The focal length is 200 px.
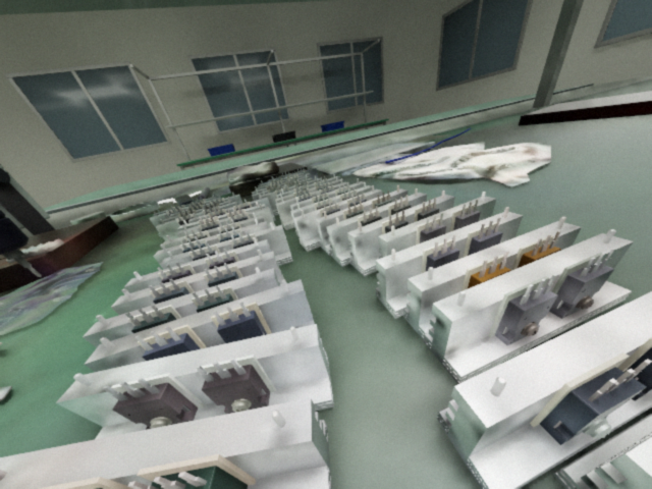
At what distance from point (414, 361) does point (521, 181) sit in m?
0.253

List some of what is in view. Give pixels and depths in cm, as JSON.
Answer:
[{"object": "crumpled white sheet", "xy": [499, 160], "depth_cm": 25.7}, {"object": "heat sink bar", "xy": [582, 376], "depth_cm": 4.8}]

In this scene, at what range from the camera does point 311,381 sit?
0.080m

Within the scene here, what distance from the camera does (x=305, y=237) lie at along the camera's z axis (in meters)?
0.180

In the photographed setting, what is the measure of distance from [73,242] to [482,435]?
1.433 ft

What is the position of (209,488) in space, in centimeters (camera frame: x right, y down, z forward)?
(-2.7, 5.6, 4.5)

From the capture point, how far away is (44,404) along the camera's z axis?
0.099m

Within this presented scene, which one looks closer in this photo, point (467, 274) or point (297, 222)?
point (467, 274)

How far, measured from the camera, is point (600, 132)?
1.122ft

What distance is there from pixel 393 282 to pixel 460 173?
23.5 cm

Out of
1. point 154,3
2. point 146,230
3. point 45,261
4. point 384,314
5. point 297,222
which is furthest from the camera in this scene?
point 154,3

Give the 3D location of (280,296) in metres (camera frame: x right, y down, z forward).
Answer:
(-0.021, 0.025, 0.094)

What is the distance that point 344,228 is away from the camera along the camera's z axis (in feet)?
0.482

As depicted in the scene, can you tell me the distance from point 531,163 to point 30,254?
0.620 meters

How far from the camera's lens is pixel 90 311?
161 mm

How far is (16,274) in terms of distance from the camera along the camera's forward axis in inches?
8.59

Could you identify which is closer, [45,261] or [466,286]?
[466,286]

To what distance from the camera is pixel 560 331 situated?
0.084 metres
